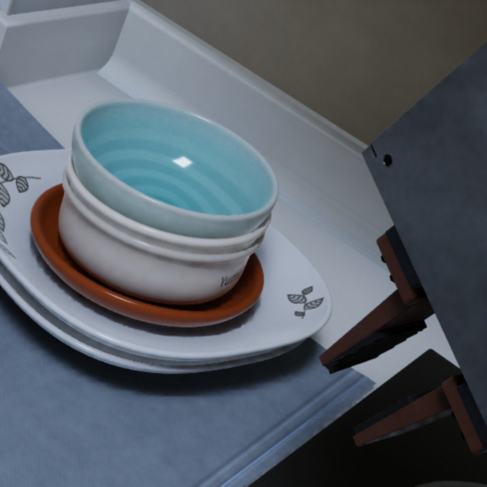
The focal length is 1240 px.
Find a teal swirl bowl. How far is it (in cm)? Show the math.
Position in the image: (202, 194)
Endpoints: (71, 136), (275, 203)
Size in the image = sqrt((275 - 71)^2 + (203 - 136)^2) = 215 px
Physical size ≈ 11.6 cm
Distance from the camera = focal length * physical size / size in the image = 1240 * 11.6 / 215 = 66.9 cm
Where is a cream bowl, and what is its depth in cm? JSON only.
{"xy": [154, 238], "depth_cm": 64.3}
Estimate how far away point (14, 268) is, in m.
0.639
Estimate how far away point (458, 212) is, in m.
0.416
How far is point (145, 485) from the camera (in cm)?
59.7
